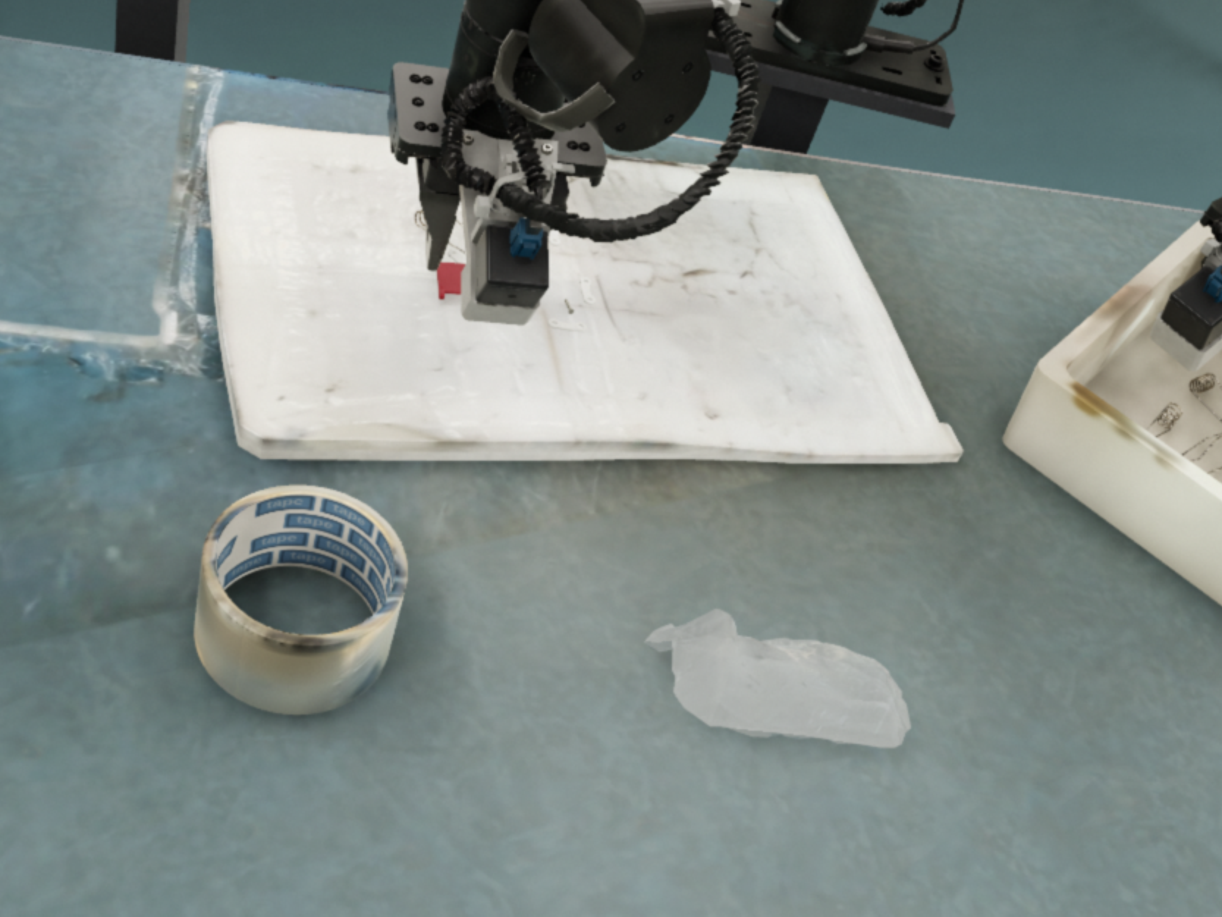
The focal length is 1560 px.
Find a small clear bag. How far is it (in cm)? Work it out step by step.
Pixel: (750, 703)
Endpoints: (650, 647), (910, 727)
Size in pixels = sqrt((910 - 650)**2 + (727 - 647)**2) = 272 px
Actual size ~ 12.4 cm
Distance = focal length * actual size / size in pixels = 1560 * 12.4 / 272 = 71.1 cm
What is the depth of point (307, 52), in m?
2.30
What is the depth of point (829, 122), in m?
2.51
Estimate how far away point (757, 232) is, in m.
0.95
